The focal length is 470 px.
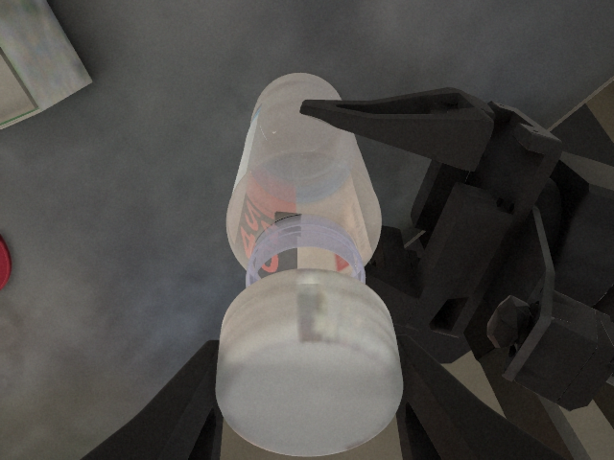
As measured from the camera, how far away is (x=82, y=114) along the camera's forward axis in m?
0.305

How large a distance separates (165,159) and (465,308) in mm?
217

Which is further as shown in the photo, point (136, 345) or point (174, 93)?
point (136, 345)

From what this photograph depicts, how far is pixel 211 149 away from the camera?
1.046 feet

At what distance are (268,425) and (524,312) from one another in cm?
9.2

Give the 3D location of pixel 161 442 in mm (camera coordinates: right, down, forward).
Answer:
(-21, 30, 67)

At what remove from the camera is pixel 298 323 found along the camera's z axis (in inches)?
3.54

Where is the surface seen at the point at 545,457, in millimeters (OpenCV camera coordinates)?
(31, 30, 62)

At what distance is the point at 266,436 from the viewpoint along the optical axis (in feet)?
0.338

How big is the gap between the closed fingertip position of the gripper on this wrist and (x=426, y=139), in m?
0.111

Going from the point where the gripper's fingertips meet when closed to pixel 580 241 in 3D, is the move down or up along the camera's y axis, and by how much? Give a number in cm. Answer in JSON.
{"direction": "up", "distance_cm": 2.6}

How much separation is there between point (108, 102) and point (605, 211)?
0.283 meters

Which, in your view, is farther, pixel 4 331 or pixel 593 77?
pixel 4 331

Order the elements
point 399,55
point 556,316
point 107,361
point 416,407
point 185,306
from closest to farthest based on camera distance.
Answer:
point 416,407 < point 556,316 < point 399,55 < point 185,306 < point 107,361

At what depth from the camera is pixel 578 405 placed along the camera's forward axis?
0.141 metres

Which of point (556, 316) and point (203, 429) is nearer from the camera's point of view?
point (203, 429)

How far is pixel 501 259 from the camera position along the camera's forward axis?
0.202m

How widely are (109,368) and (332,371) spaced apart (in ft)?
1.239

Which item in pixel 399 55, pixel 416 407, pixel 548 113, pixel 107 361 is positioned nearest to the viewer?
pixel 416 407

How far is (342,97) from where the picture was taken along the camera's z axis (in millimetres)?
304

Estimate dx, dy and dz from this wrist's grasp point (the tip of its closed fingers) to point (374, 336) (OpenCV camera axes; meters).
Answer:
(0.013, -0.009, -0.018)

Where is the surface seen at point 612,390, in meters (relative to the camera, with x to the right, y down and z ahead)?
(0.318, 0.167, 0.489)

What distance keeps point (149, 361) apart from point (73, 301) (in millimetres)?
83

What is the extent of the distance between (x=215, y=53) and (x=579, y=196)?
0.709 feet

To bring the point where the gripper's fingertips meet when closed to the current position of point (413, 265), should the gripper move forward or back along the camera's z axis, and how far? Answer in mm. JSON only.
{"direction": "forward", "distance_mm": 127}

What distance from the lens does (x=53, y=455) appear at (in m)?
0.467

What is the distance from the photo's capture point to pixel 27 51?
23.7cm
